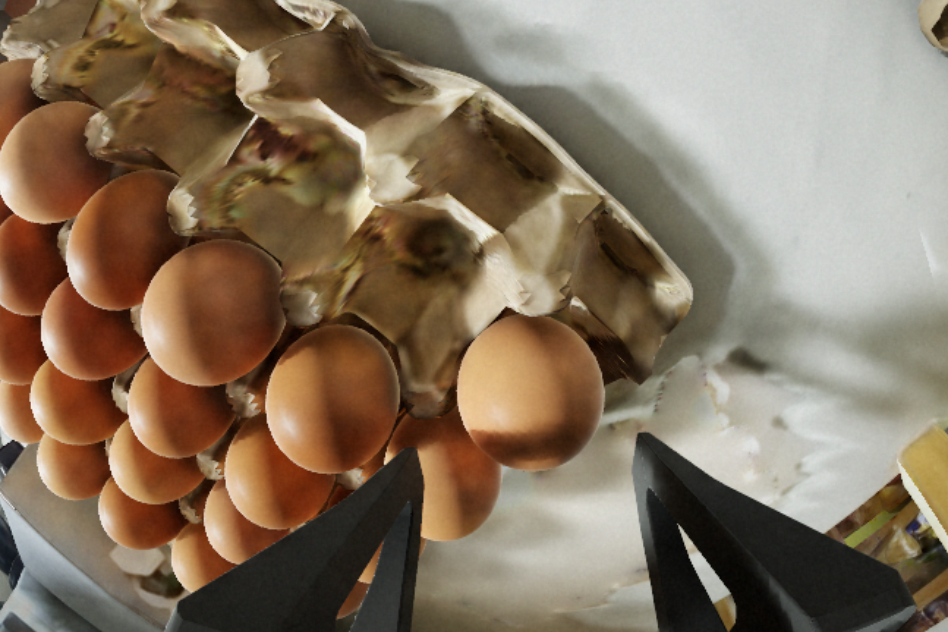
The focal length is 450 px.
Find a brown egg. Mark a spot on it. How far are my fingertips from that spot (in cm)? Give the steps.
Where the fingertips would meet: pixel (526, 460), depth ≈ 11.6 cm
Brown egg: pixel (516, 395), depth ≈ 11.1 cm
Ahead = object depth - fingertip depth = 11.1 - 11.6 = -0.5 cm
Right of the fingertips ≈ -0.3 cm
Down from the fingertips ≈ -1.8 cm
Total distance = sqrt(ahead^2 + right^2 + down^2) = sqrt((-0.5)^2 + (-0.3)^2 + (-1.8)^2) = 1.9 cm
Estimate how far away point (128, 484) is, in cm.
12.7
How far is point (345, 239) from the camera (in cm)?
12.2
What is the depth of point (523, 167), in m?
0.14
